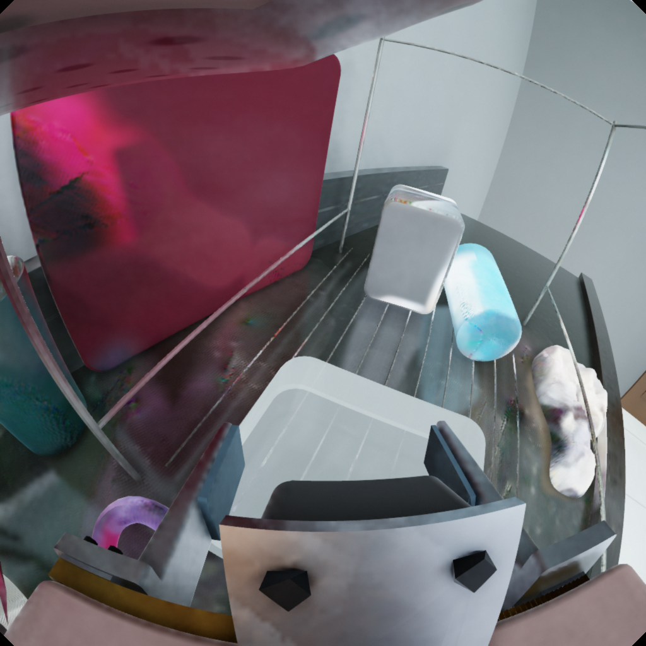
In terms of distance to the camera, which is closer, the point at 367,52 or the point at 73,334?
the point at 73,334

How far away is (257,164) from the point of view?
26.7cm

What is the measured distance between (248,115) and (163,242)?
0.14 meters

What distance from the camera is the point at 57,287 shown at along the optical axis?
0.17 metres

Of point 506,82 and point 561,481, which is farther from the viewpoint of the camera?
point 506,82

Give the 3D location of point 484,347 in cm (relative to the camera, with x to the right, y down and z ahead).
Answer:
(17.2, 2.6, 29.8)

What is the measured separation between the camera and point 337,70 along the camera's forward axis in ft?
0.86

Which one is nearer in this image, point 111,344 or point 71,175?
point 71,175

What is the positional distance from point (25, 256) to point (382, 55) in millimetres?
555

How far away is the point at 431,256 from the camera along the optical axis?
31.6 centimetres

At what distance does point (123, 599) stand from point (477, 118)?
1314 mm

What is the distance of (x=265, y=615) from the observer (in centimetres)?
1.9

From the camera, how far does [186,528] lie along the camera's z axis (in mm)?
64

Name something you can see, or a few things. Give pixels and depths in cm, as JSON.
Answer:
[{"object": "wire dish rack", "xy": [41, 346], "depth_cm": 8.8}, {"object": "blue cup", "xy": [498, 327], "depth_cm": 27.8}, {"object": "white tub", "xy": [420, 234], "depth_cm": 30.6}]

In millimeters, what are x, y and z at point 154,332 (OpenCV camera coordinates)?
(-167, 9, 273)

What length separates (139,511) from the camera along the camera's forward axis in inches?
3.96

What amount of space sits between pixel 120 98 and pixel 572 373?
21.86 inches

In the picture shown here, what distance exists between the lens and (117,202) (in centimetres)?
18.1
